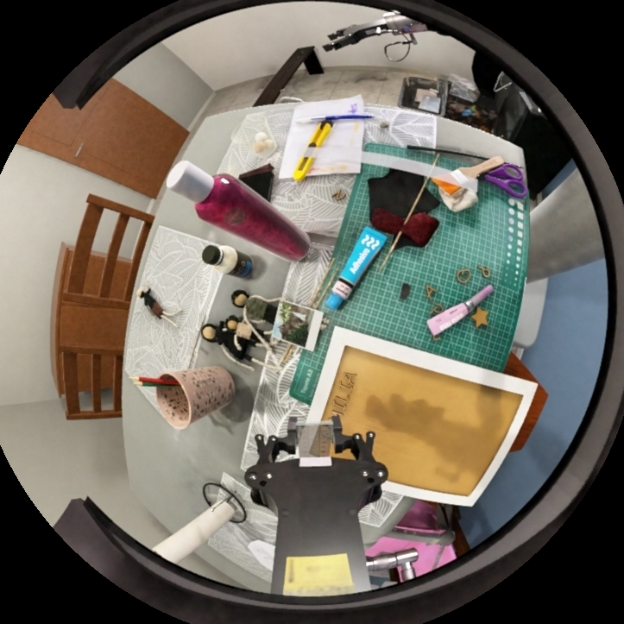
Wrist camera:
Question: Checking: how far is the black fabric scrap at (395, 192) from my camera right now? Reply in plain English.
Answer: It's roughly 30.4 centimeters from the lens.

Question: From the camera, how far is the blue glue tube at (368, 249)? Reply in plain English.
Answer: The depth is 31.0 centimeters.

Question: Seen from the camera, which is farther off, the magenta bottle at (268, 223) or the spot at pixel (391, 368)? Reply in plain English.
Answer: The farther one is the spot at pixel (391, 368).

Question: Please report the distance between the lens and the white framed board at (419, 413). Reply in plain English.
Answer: Somewhere near 28.2 centimeters.

